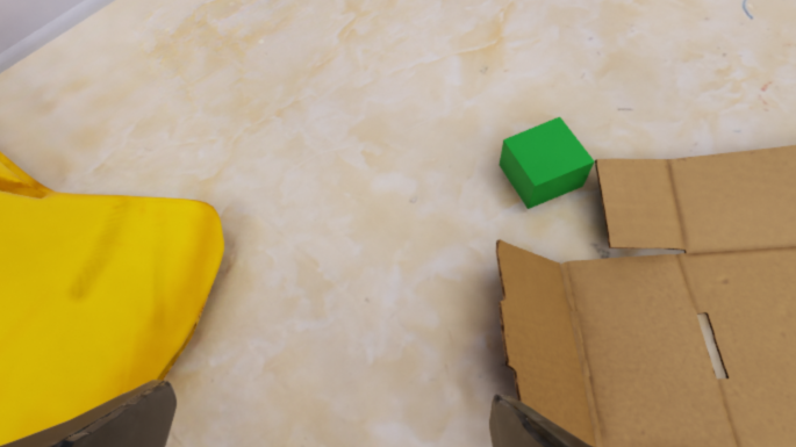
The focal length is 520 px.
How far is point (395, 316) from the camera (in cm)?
26.1
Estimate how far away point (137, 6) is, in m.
0.405
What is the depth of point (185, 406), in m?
0.260
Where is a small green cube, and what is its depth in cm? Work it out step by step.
Pixel: (533, 172)
Edges: (532, 127), (560, 195)
Apparent span = sqrt((560 - 532)^2 + (195 - 127)^2) = 74 px
Actual span ≈ 3.8 cm
Distance from the camera = focal length * actual span / apparent span = 520 * 3.8 / 74 = 26.7 cm
